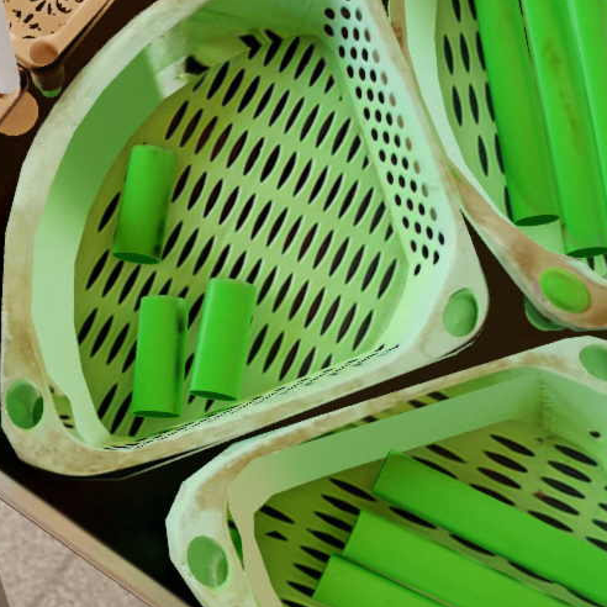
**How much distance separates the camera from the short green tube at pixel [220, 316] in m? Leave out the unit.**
0.970

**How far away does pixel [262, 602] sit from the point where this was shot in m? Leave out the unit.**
0.899

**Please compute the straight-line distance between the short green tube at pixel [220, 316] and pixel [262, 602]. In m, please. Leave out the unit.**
0.183

